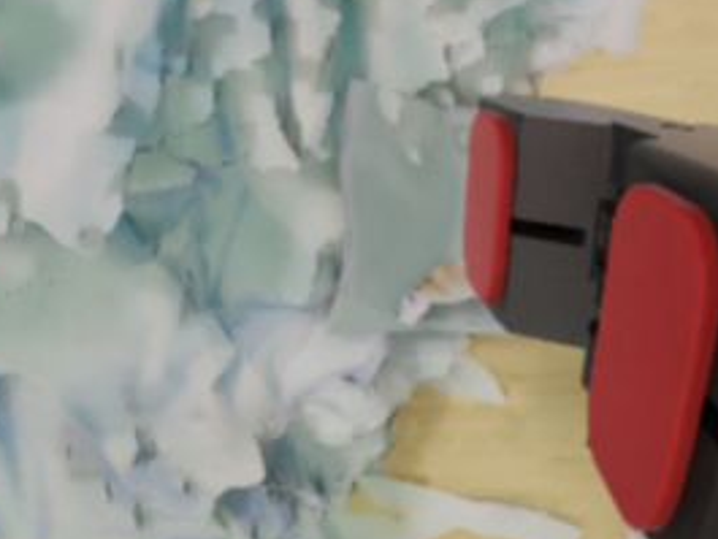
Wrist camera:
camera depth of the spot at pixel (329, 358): 13.6 inches
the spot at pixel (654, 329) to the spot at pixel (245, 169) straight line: 9.9 inches
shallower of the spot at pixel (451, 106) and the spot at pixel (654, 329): The spot at pixel (654, 329)
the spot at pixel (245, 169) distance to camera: 12.5 inches
